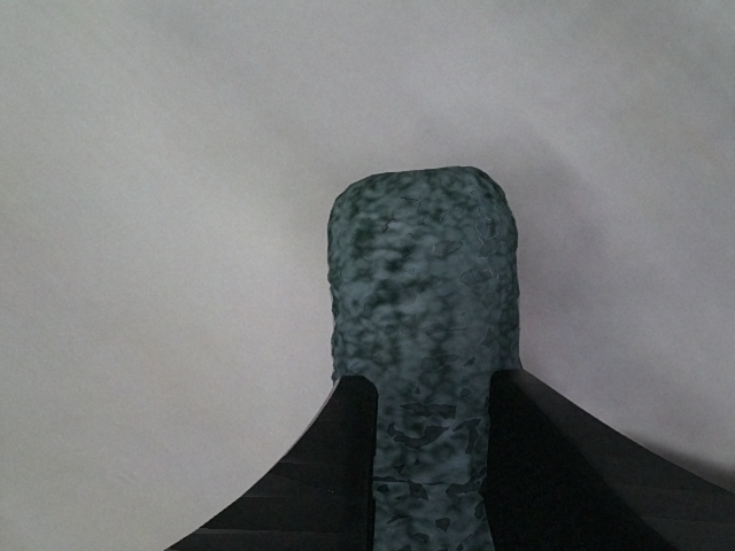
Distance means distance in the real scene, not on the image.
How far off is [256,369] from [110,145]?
3.60 inches

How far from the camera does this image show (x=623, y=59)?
159mm

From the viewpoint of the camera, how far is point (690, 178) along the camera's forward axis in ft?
0.545

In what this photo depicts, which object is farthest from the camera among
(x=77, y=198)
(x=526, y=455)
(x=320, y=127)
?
(x=77, y=198)

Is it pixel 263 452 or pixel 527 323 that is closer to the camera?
pixel 527 323

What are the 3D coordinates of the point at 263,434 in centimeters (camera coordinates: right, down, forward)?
(-4.0, 6.1, 22.5)

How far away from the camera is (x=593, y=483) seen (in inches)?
2.38

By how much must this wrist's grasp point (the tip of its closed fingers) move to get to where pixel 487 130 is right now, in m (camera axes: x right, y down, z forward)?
(0.024, -0.070, 0.068)

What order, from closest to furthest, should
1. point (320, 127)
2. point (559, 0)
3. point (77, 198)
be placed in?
1. point (559, 0)
2. point (320, 127)
3. point (77, 198)

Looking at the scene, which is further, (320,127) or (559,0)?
(320,127)

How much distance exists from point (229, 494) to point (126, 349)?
7.1 centimetres

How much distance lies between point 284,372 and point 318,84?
10.1cm

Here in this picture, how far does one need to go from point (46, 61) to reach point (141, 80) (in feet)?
0.109

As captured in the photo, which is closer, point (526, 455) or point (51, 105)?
point (526, 455)

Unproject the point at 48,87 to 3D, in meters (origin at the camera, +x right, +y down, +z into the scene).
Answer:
(-0.104, -0.061, 0.193)

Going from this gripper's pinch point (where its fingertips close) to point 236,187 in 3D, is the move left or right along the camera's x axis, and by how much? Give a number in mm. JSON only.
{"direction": "left", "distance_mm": 54}

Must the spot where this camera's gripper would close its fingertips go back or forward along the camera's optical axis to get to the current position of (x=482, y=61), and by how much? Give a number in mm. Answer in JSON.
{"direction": "forward", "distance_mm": 62}

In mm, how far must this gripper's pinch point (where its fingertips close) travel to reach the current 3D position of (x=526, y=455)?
26

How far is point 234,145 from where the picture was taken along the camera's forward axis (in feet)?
0.616

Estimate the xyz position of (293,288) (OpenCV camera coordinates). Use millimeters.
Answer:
(-25, 4, 201)

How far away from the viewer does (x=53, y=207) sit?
0.208 metres

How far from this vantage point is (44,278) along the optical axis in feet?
0.718

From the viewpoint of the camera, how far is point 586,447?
6.9 centimetres

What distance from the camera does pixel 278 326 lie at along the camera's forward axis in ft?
0.680

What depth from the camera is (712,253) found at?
17.2 cm

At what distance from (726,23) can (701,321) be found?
0.084m
